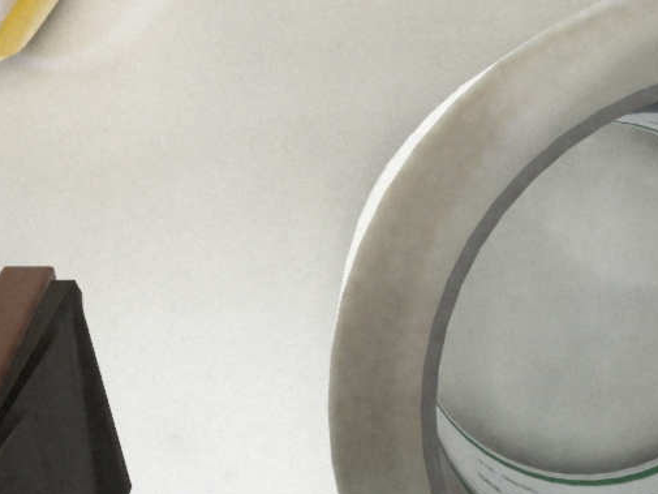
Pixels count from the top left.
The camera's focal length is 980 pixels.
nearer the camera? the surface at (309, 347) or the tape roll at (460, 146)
tape roll at (460, 146)
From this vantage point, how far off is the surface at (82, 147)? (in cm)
21.2
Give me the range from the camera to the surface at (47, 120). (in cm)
21.2
